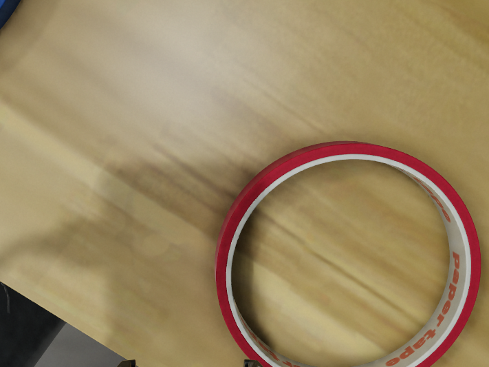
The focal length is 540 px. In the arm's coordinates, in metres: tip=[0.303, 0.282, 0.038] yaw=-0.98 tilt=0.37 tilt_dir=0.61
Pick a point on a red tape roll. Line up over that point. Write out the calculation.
Red tape roll: pixel (454, 321)
Where the gripper would land: (190, 292)
Offset right in the picture ≈ 0.086 m
Offset up in the picture ≈ -0.006 m
Picture right, in the arm's axes = (cos(yaw), sin(yaw)) = (cos(-0.98), sin(-0.98)) = (0.557, -0.830)
Picture up, in the arm's axes = (-sin(yaw), cos(yaw)) = (0.830, 0.557)
Move = offset right × picture right + offset up × picture up = 0.086 × (0.557, -0.830) + (-0.006) × (0.830, 0.557) = (0.043, -0.075) m
Goal = tip + move = (0.303, 0.282) + (0.043, -0.075) = (0.346, 0.207) m
Distance to move = √(0.043² + (-0.075)²) = 0.086 m
Lined up to begin with (within 0.02 m)? 0.086 ≥ 0.02, so no
